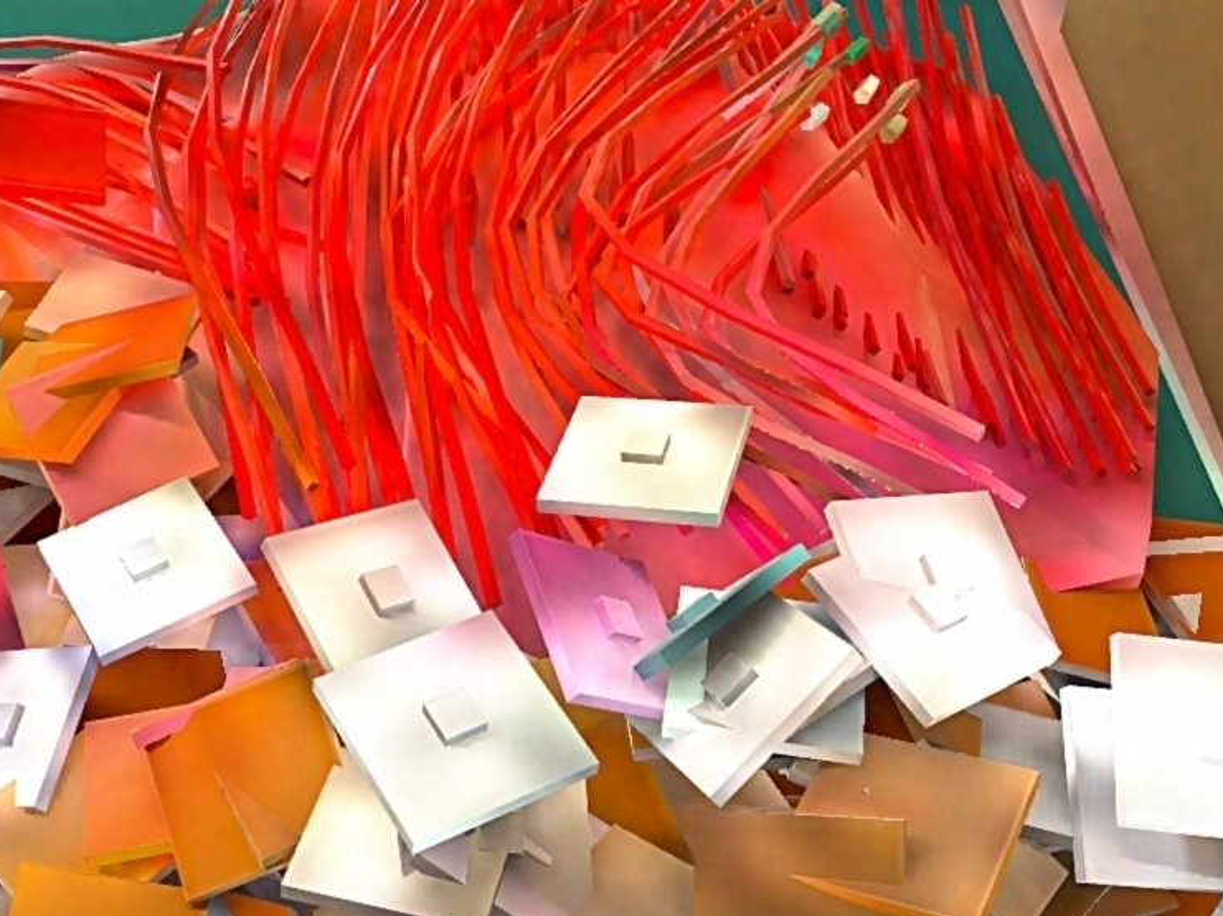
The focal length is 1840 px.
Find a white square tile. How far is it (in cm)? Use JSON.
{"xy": [119, 603], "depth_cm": 23.5}
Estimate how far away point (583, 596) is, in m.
0.211
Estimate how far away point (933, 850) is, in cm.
19.1
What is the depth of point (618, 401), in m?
0.234
